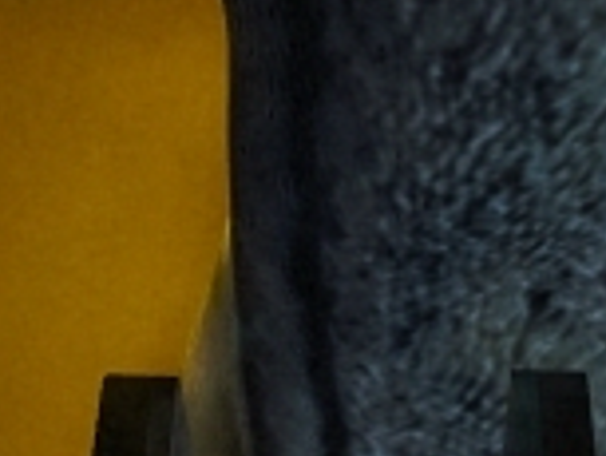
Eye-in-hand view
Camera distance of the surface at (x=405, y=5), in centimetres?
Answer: 11.7 centimetres
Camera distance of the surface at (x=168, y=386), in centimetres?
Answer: 12.7 centimetres
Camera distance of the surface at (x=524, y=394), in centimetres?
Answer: 12.5 centimetres
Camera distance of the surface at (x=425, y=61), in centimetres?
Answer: 12.0 centimetres
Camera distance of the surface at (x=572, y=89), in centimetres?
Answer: 12.3 centimetres
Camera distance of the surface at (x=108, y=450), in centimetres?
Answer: 12.3 centimetres
